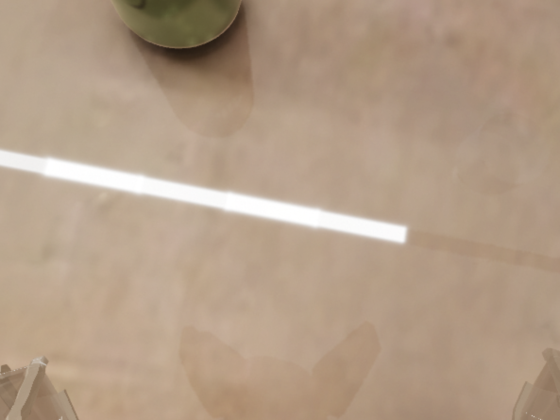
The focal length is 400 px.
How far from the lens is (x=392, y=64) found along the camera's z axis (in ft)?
0.708

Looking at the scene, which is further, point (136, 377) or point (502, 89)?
point (502, 89)

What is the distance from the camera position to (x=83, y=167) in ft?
0.664

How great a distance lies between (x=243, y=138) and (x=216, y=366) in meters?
0.112

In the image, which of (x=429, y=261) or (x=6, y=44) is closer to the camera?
(x=429, y=261)

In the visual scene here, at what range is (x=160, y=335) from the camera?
18.6cm

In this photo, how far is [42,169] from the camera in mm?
202

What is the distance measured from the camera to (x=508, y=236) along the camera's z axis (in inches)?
7.76

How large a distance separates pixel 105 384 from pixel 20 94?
14.8 cm

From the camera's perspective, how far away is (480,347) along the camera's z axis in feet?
0.610

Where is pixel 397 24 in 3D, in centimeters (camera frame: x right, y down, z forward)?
(6.6, -10.3, 22.1)

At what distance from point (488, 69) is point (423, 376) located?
6.59 inches

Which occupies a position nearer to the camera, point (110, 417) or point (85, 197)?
point (110, 417)

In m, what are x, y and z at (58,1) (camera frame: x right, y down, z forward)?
(-0.116, -0.109, 0.220)

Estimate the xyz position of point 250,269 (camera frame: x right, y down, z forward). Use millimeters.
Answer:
(-14, 29, 193)

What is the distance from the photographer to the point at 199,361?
184mm

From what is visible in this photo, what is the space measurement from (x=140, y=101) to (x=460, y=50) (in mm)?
175

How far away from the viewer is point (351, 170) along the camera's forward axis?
20.3 cm

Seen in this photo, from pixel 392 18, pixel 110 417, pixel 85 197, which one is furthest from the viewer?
pixel 392 18

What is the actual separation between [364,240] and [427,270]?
35 millimetres

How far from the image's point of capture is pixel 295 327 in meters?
0.187

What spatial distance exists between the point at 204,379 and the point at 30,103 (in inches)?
6.35

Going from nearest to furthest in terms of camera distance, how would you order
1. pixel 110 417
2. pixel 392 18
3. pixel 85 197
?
pixel 110 417, pixel 85 197, pixel 392 18
